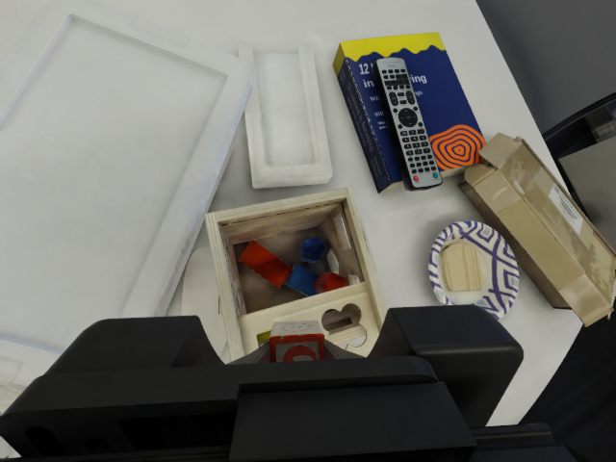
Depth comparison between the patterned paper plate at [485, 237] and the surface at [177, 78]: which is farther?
patterned paper plate at [485, 237]
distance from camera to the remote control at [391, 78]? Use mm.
374
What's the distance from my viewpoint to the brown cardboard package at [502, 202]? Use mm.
374
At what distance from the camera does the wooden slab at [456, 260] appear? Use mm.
403
